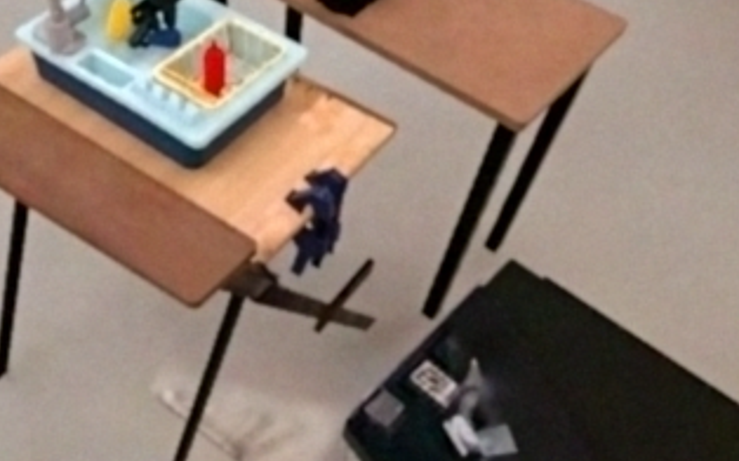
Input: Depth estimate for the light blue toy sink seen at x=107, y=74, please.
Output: 109.2 cm
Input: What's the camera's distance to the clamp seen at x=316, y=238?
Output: 109.3 cm
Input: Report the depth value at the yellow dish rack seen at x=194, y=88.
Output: 105.6 cm
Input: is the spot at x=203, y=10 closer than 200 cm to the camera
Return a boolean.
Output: true
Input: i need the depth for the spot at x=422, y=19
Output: 139.9 cm
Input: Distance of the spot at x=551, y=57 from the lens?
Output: 137.3 cm
